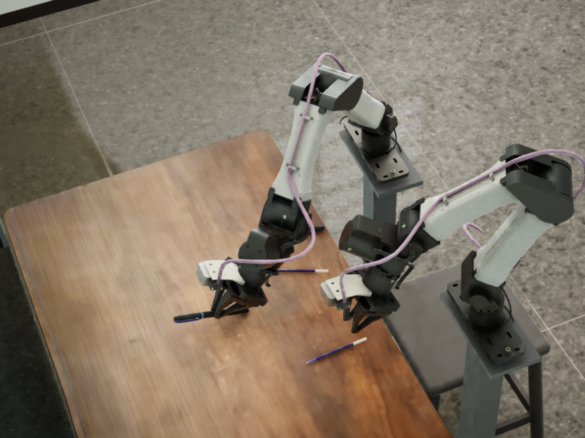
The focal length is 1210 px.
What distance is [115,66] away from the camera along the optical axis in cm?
402.3

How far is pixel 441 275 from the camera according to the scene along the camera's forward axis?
2769mm

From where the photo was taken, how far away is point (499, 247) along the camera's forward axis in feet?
6.798

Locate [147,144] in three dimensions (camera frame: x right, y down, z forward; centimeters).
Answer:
(-45.1, -23.2, 376.0)

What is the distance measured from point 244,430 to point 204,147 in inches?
29.33

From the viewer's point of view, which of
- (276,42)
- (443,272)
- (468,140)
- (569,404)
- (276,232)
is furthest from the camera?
(276,42)

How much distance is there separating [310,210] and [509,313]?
1.603 ft

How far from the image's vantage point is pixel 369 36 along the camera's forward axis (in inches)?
160.23

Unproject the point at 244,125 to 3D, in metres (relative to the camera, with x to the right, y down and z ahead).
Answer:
(-0.152, -0.296, 3.801)

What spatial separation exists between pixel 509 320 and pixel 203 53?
210.3 centimetres

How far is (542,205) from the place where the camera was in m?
1.953

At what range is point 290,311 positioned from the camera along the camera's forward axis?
7.694ft

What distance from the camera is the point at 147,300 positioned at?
238.0cm

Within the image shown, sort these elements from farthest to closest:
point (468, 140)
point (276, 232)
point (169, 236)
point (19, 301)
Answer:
point (468, 140), point (19, 301), point (169, 236), point (276, 232)

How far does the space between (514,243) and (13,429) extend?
156.6 cm

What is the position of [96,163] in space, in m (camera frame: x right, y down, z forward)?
(-0.603, -0.169, 3.712)

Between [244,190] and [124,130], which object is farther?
[124,130]

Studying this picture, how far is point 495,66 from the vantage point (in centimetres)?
393.8

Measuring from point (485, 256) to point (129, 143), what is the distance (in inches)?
74.22

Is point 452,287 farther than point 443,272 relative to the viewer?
No

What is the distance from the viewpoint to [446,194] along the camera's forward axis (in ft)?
6.674

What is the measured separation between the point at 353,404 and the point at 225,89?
1.916 m

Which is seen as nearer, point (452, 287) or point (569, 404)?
point (452, 287)
